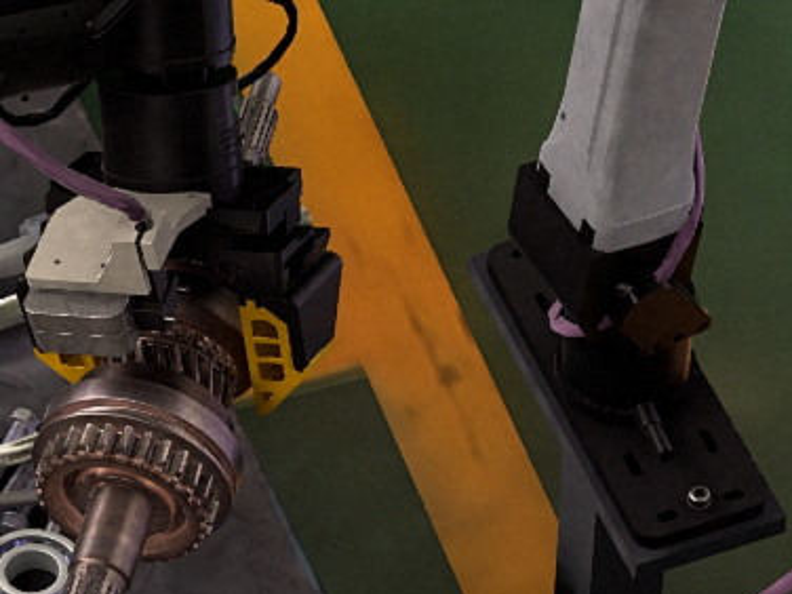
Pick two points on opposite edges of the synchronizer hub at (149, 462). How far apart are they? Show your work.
Real size ≈ 8.3 cm
Endpoints: (40, 429), (237, 490)
Apparent size = √((237 − 40)² + (490 − 429)²) = 206 px
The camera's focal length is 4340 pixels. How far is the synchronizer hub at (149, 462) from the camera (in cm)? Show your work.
Depth = focal length × real size / apparent size = 4340 × 8.3 / 206 = 174.9 cm
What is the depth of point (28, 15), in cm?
168.5
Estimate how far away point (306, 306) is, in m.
1.765
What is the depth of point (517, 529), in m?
2.945
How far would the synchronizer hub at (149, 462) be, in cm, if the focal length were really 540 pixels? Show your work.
Depth = focal length × real size / apparent size = 540 × 8.3 / 206 = 21.8 cm
